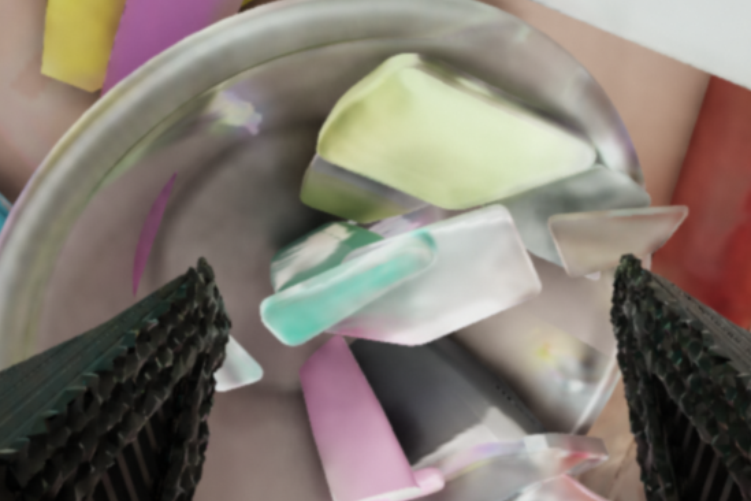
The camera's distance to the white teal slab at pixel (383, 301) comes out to 20 cm.
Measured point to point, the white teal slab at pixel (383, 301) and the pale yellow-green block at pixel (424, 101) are 5 cm apart.
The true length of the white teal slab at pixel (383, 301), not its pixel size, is 6 cm.
